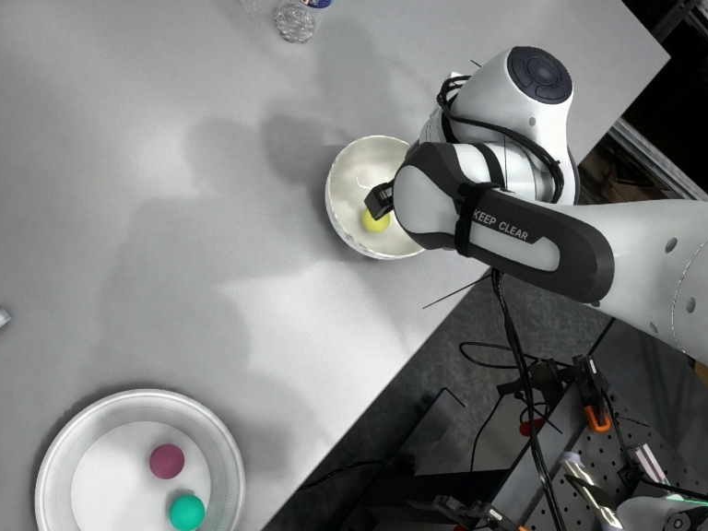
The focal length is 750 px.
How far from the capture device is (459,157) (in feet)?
2.215

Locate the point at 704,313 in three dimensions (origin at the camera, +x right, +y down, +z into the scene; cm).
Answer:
(22.6, 3.1, 47.9)

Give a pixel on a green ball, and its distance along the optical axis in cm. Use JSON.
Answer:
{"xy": [188, 519], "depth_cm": 84.5}

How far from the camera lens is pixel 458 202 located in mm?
634

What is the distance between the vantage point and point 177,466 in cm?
85.9

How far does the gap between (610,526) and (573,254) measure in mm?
341

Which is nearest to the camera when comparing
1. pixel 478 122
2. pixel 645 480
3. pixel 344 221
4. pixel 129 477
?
pixel 478 122

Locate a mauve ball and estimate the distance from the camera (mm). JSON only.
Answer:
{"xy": [168, 460], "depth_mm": 853}

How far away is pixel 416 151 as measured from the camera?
2.273 feet

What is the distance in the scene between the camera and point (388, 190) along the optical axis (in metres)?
0.894

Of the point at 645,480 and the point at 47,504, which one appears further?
the point at 645,480

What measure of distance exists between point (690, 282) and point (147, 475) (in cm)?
64.6

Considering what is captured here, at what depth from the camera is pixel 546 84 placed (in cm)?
68.5

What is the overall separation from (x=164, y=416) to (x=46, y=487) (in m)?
0.145

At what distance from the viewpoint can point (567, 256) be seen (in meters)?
0.544

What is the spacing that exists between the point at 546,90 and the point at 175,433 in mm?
573

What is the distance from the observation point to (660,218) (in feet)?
1.721

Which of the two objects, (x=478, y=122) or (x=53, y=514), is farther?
(x=53, y=514)

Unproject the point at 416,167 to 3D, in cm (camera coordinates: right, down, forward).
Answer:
(5.6, -8.9, 67.8)
